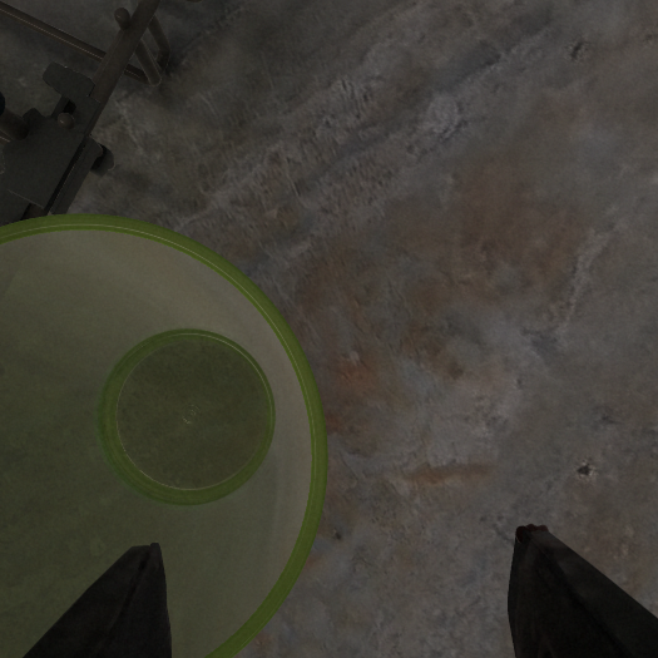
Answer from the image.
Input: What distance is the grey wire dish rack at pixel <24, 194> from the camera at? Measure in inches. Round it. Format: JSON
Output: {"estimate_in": 7}
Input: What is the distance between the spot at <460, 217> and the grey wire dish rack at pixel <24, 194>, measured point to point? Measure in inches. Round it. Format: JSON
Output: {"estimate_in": 6}
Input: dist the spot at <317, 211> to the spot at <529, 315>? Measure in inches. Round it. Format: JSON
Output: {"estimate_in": 3}
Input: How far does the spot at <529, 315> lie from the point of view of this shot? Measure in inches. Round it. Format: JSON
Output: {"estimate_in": 11}
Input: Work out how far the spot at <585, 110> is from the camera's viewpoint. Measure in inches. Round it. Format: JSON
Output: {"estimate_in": 11}
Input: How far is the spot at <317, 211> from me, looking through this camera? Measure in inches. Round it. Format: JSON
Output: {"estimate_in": 11}
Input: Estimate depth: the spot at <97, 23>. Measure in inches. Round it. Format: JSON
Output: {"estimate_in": 11}
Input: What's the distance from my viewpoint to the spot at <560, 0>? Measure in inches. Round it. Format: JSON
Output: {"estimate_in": 11}
